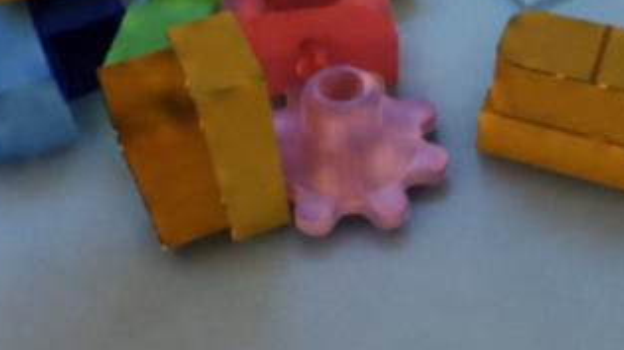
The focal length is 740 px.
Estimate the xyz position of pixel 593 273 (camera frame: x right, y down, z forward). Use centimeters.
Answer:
(8.3, 2.9, 21.3)

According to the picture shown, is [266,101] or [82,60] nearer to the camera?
[266,101]

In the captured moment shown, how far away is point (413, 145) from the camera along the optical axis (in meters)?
0.238

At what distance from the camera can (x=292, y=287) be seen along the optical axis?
0.719 ft

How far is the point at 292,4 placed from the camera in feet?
0.798

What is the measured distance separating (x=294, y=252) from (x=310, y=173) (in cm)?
2.5

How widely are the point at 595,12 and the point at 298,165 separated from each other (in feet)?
0.473

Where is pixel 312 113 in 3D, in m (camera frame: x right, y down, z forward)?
(0.000, -0.019, 0.223)

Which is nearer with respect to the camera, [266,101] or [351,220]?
[266,101]

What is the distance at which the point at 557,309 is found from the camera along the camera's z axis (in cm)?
20.6

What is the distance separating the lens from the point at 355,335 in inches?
8.16

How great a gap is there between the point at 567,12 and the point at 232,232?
16.4 cm

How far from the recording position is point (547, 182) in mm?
236

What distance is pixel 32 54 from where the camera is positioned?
25.0cm

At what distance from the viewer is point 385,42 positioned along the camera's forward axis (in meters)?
0.257

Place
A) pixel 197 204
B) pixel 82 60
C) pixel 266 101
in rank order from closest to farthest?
pixel 266 101 < pixel 197 204 < pixel 82 60

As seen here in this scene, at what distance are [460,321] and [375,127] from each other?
64mm
